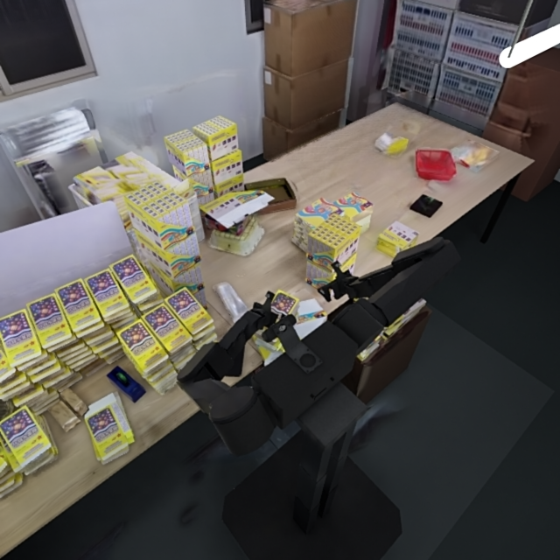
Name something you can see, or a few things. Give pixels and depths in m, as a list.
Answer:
- display box (169, 227): 1.491 m

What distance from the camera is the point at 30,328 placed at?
141.0 cm

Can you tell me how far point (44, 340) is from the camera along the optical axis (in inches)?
55.25

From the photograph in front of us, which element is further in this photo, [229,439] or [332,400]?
[332,400]

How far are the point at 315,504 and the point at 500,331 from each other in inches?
74.85

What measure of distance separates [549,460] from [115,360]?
88.17 inches

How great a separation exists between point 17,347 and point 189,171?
1164 mm

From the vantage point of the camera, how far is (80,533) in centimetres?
192.8

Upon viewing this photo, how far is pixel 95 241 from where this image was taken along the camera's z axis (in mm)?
1592

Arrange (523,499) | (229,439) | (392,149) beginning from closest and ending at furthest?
1. (229,439)
2. (523,499)
3. (392,149)

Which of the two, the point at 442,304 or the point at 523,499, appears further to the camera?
the point at 442,304

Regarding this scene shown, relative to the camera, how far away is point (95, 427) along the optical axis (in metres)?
1.526

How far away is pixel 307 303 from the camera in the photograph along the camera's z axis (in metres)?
1.904

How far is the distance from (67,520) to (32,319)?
1156 millimetres

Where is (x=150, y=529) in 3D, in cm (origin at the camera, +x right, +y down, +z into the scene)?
(-61.2, 118.4, 193.8)

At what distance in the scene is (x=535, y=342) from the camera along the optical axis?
265.3 centimetres

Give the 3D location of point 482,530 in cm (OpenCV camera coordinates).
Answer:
(95.9, 118.7, 193.6)

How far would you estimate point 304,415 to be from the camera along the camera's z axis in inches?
40.54
